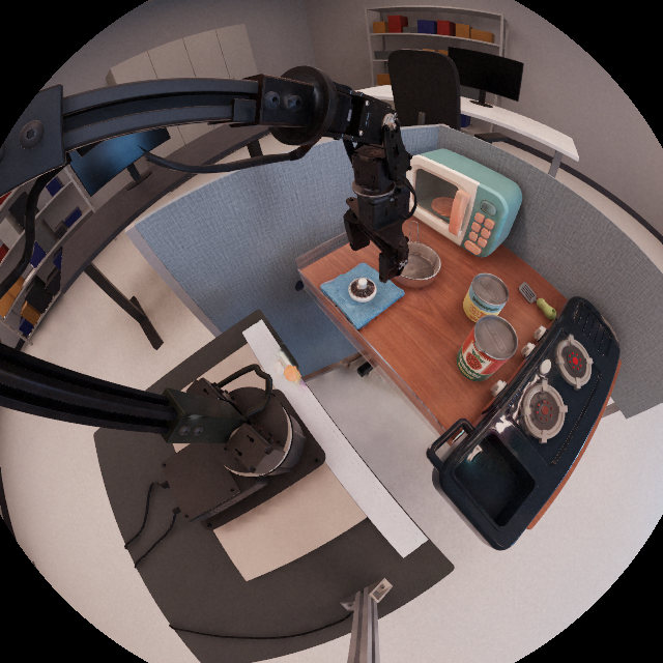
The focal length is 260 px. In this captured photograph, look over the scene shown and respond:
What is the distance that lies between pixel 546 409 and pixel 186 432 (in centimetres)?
40.4

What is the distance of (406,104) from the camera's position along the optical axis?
99.9 cm

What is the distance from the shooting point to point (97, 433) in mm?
368

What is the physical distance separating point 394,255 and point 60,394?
0.272 m

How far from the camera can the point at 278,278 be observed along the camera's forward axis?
2.025ft

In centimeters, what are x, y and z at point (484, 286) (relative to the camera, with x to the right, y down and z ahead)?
(24.4, -7.2, 36.4)

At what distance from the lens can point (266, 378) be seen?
255mm

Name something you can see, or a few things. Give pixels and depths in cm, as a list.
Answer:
- tomato sauce can (489,341): 29.2 cm
- dark blue toy stove (523,434): 25.4 cm

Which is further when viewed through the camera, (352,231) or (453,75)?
(453,75)

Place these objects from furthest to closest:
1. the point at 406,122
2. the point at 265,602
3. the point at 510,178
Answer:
the point at 406,122, the point at 510,178, the point at 265,602

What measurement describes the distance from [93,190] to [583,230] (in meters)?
1.975

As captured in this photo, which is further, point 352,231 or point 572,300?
point 572,300

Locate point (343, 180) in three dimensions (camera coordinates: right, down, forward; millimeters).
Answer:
(24, -304, 466)

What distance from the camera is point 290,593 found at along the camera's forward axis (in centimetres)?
22.4

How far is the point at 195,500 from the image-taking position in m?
0.237

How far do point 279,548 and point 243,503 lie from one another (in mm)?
79

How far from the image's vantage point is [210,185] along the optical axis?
0.369m

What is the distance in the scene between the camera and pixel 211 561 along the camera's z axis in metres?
0.250
